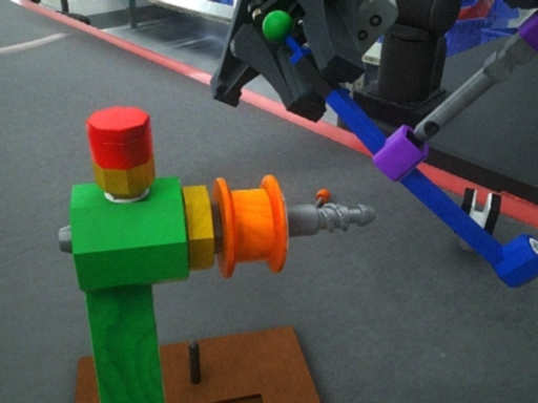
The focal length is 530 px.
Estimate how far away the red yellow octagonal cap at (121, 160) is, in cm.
15.6
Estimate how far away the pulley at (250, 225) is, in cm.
16.6
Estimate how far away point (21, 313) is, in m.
0.356
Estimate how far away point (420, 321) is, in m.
0.364
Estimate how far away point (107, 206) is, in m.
0.152
